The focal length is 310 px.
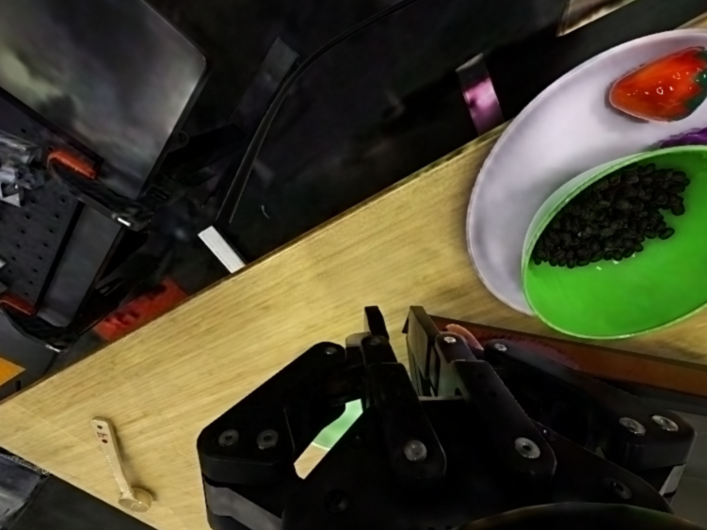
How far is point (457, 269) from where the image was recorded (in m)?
0.329

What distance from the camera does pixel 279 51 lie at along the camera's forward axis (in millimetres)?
833

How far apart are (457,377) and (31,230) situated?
491 mm

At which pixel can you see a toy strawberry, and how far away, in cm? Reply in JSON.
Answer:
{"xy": [677, 87], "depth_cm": 20.1}

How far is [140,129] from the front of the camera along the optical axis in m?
0.312

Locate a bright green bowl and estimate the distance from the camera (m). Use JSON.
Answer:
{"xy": [674, 280], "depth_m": 0.261}

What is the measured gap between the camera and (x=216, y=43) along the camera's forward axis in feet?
3.071

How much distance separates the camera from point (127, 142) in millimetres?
319

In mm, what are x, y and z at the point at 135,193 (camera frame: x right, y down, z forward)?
(-242, -79, 347)

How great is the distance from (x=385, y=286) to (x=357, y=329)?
7.2 cm

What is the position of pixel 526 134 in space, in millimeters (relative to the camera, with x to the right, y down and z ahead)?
(143, -108, 256)

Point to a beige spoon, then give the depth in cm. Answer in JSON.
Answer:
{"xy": [144, 501], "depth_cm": 62.8}

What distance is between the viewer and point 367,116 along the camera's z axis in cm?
100.5

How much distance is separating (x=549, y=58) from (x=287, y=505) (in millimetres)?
1199

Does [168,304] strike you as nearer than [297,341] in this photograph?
No

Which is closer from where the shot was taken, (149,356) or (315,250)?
(315,250)

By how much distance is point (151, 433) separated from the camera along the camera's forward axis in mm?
536

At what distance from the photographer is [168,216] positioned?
1240 millimetres

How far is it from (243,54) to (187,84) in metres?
0.827

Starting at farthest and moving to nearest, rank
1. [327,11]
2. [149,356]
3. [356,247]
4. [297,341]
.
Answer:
[327,11] > [149,356] > [297,341] > [356,247]
